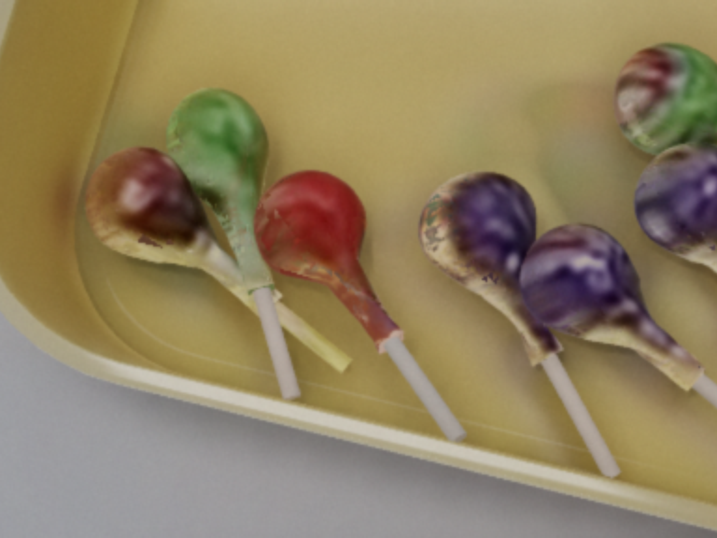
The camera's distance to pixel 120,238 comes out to 459 mm.
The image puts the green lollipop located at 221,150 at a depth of 458 mm.
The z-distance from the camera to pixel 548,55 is 485 mm.
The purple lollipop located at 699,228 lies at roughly 450 mm from the camera.
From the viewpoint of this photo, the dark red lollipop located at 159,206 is 457 mm away.
